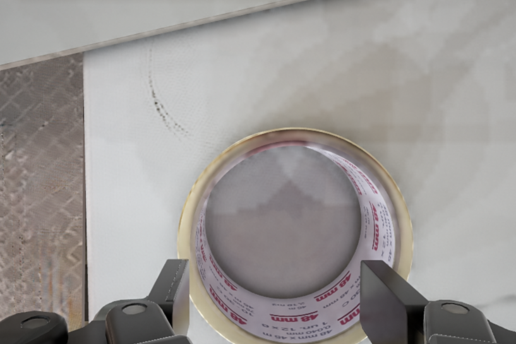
The pale yellow tape roll located at 327,310 — how much sideways and how much up or down to line up (mm)?
=> Right: 28 millimeters / down: 29 millimeters.
what's the side-to-side gap from the fingers to pixel 420,267
(in mm)
=> Right: 80 millimeters.
In this wrist-cam shot, is pixel 321,89 on the left or the right side of the fingers?
=> Right.
How far in the gripper's pointing direction does the pale yellow tape roll located at 327,310 lie beyond the fingertips (mm)?
=> 49 millimeters.
With 100 millimeters more along my pointing direction, would I still be short of pixel 321,89? True or false?
=> False.
